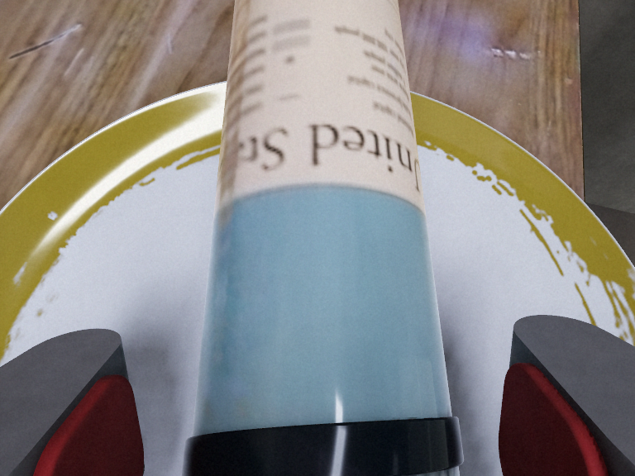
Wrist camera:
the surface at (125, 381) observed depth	8.0 cm
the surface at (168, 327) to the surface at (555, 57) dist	23.7 cm
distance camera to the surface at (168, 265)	15.8 cm
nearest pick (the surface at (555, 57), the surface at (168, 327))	the surface at (168, 327)
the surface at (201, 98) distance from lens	17.4 cm
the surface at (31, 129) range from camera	18.1 cm
